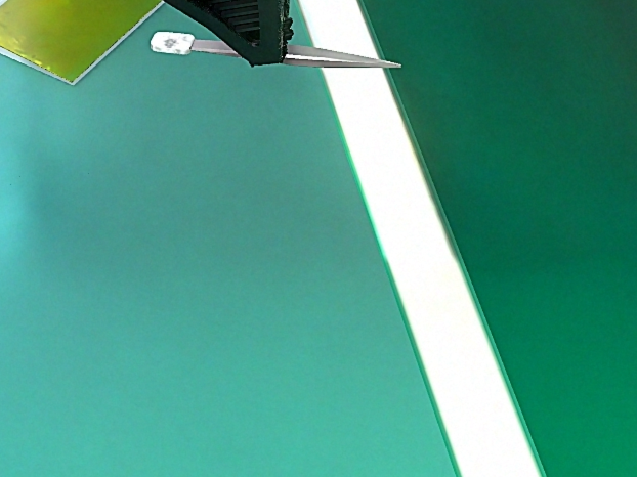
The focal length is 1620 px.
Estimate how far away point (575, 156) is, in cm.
84.7
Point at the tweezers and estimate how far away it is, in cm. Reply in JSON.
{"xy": [316, 58], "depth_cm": 77.1}
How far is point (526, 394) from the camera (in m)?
0.738
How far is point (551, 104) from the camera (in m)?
0.874
